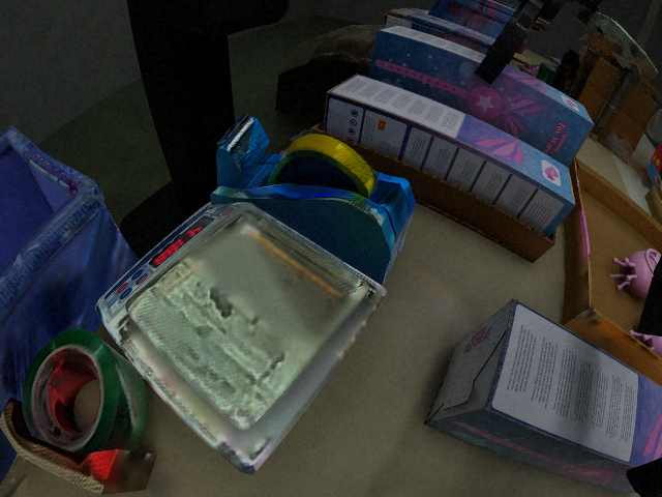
Distance of the spot at (243,408) from the lens, in centimetres?
Approximately 15.5 cm.

Distance of the big brown carton at pixel (627,121) from the lens, in centimetres?
Approximately 55.4 cm.

Distance of the digital scale at pixel (233,286) from the lens, in centimetres?
Approximately 20.3 cm.

